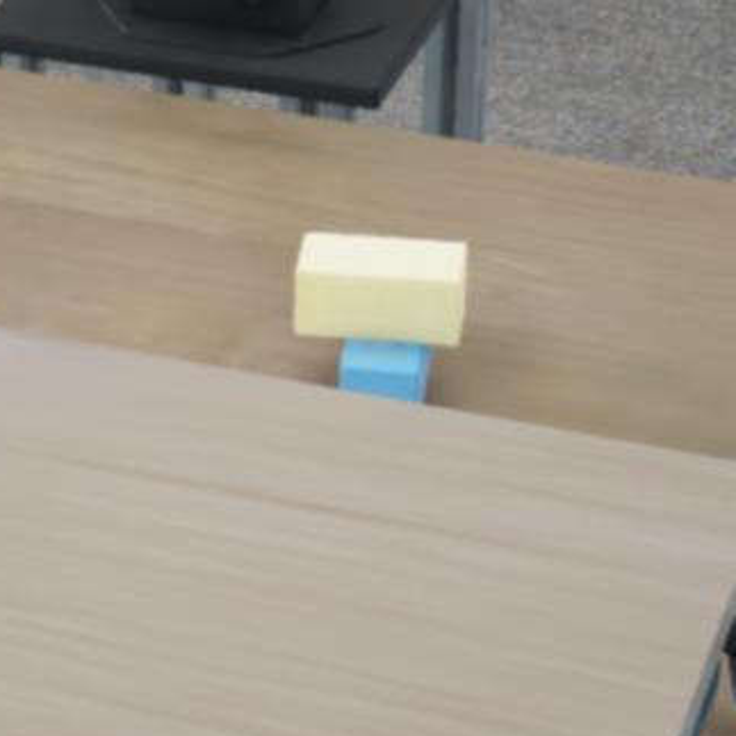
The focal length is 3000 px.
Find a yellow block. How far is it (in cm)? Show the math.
Location: (377, 301)
Endpoints: (296, 283), (464, 295)
Apparent size = sqrt((464 - 296)^2 + (295 - 283)^2) = 168 px
True size ≈ 6.2 cm
Distance = focal length * true size / apparent size = 3000 * 6.2 / 168 = 110.7 cm
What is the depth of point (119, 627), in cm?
81.2
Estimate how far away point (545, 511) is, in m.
0.854
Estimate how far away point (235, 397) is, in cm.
90.7
